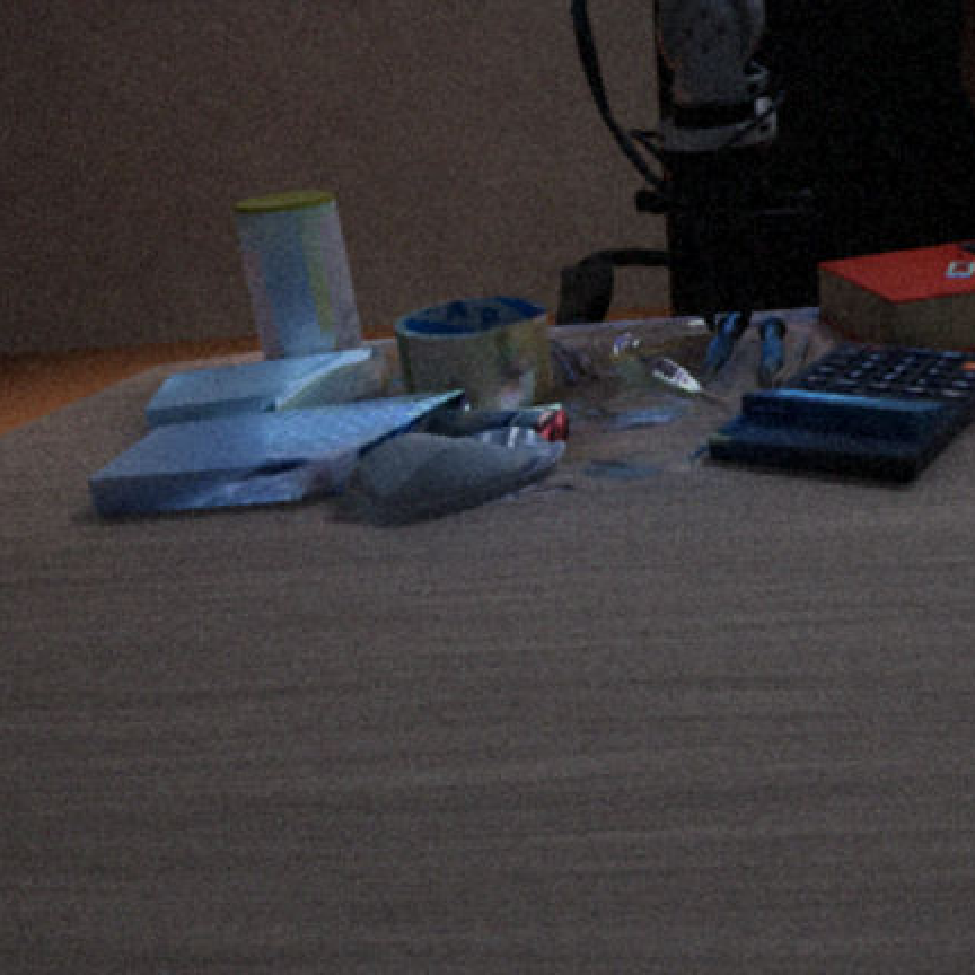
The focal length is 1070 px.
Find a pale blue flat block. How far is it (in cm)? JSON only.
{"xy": [330, 436], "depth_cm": 55.5}
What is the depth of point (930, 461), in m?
0.499
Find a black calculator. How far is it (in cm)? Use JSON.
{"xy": [903, 402], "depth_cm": 53.0}
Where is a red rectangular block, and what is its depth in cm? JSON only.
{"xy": [858, 305], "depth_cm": 67.3}
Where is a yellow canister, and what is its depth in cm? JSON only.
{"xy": [305, 265], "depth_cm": 67.4}
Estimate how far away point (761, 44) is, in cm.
125.7
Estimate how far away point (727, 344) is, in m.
0.663
